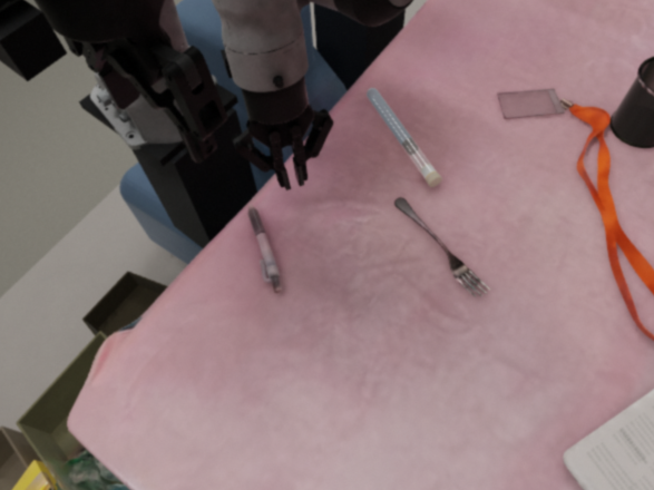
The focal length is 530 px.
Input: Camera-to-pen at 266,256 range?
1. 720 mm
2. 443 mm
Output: 1. 720 mm
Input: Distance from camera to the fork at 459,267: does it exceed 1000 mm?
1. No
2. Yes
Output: 1. No
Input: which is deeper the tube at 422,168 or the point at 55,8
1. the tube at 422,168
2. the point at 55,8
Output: 1. the tube at 422,168
